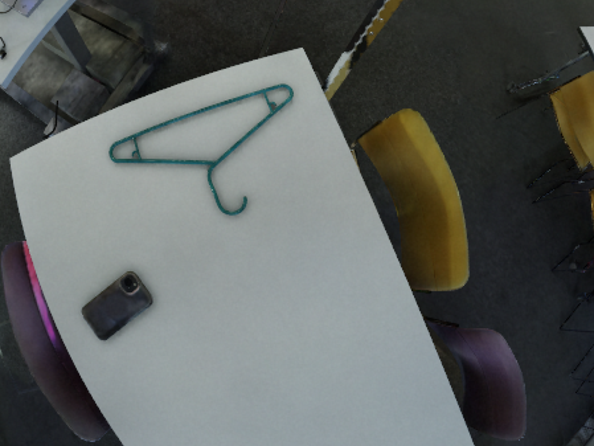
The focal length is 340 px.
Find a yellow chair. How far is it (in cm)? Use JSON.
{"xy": [426, 219], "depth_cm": 89.4}
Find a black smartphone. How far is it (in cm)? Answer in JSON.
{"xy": [117, 306], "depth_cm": 52.6}
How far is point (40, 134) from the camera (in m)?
1.129
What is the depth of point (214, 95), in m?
0.677
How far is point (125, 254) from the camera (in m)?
0.561
